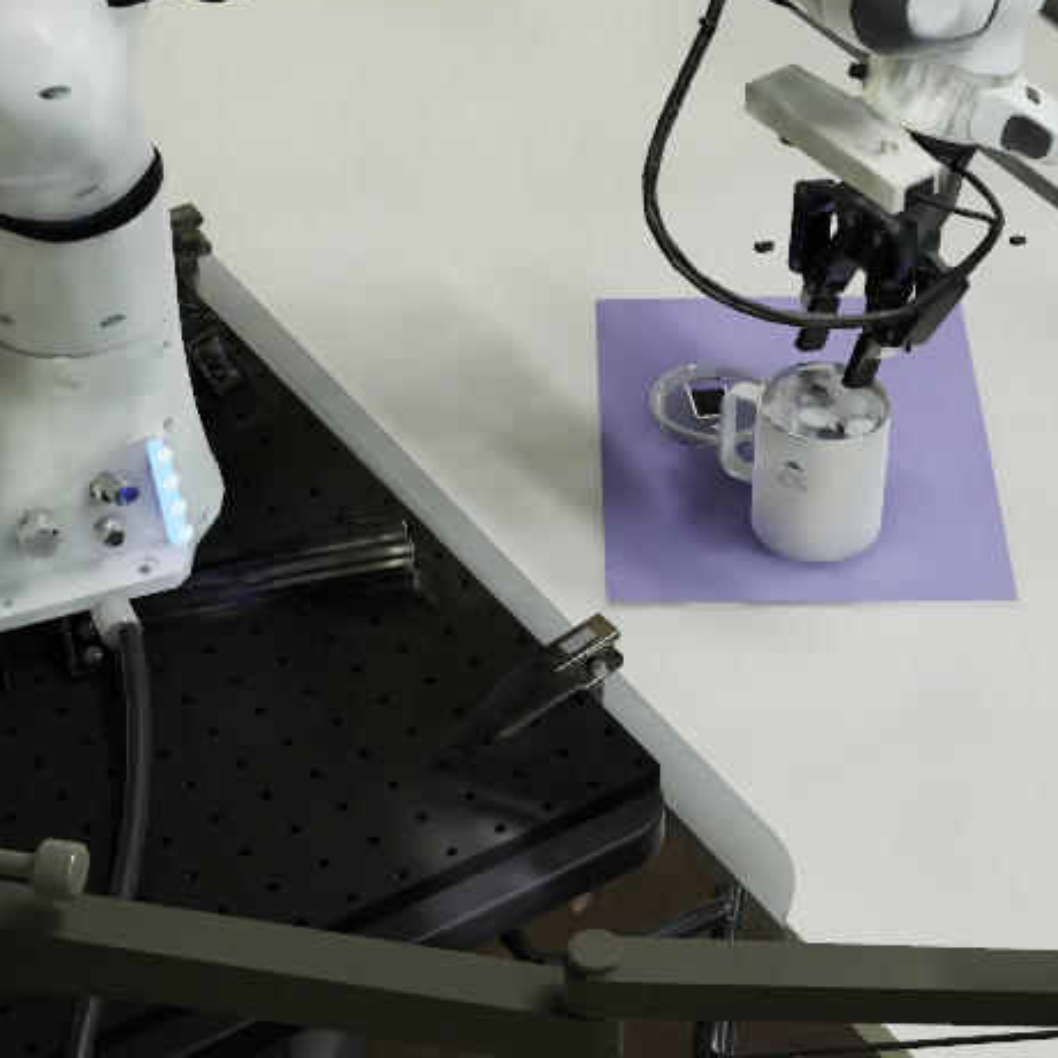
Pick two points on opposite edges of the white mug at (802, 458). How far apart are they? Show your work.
True size ~ 12.7 cm
Edge pixels: (797, 558), (807, 361)
Size in pixels = sqrt((807 - 797)**2 + (558 - 361)**2) = 197 px
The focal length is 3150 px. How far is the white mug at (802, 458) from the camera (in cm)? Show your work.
Depth = focal length * true size / size in pixels = 3150 * 12.7 / 197 = 203.1 cm
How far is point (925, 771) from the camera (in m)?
1.874
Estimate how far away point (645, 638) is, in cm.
195.8
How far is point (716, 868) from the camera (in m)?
1.826
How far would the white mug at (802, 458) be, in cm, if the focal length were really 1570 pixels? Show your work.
Depth = focal length * true size / size in pixels = 1570 * 12.7 / 197 = 101.2 cm
